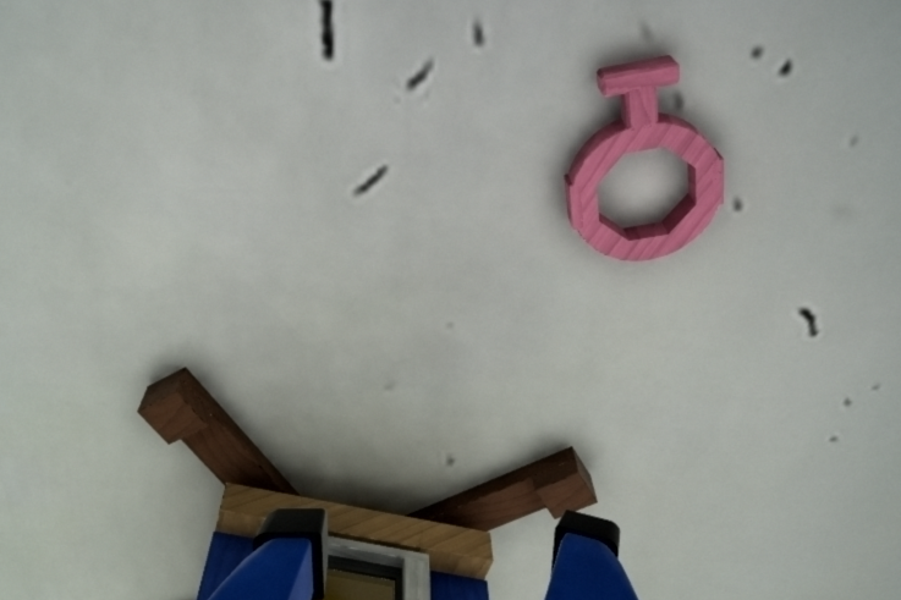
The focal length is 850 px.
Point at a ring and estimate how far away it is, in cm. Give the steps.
Location: (604, 236)
Edges: (563, 175), (712, 147)
Span in pixels = sqrt((712 - 563)^2 + (175 - 147)^2) = 152 px
Actual span: about 3.4 cm
Distance = focal length * actual span / span in pixels = 850 * 3.4 / 152 = 19.0 cm
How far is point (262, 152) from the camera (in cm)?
20.5
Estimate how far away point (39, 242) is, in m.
0.218
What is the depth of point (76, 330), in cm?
23.3
